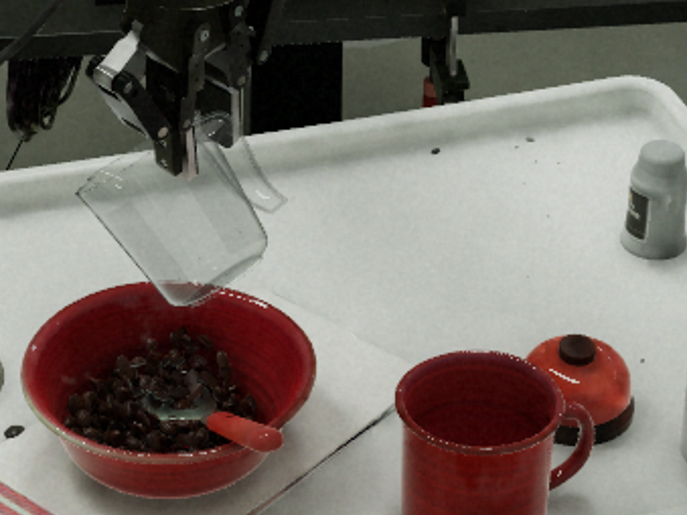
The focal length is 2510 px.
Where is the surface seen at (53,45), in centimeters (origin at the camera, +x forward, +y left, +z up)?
(171.9, 19.9, 14.5)

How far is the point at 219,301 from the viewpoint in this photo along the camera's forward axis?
1466 millimetres

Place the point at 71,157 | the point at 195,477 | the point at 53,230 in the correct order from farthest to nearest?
the point at 71,157
the point at 53,230
the point at 195,477

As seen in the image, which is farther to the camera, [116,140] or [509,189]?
[116,140]

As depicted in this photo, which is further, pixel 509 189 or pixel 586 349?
pixel 509 189

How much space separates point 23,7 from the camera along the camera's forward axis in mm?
1746

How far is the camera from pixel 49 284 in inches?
61.86

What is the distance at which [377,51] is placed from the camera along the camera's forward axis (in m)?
3.31

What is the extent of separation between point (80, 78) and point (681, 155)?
175.0cm

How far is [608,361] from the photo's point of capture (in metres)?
1.45

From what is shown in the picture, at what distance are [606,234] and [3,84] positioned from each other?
171.0cm

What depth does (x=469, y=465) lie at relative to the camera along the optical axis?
1.32 m

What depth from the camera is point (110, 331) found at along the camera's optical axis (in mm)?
1463

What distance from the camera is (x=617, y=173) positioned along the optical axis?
1694 mm

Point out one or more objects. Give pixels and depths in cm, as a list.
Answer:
- clear measuring cup (163, 234): 133.8 cm
- red mug (495, 430): 141.0 cm

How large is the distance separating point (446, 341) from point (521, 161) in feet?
0.71

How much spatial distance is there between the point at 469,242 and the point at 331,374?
17.3cm

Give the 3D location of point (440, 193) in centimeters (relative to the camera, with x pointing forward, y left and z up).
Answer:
(166.8, -6.5, 4.2)
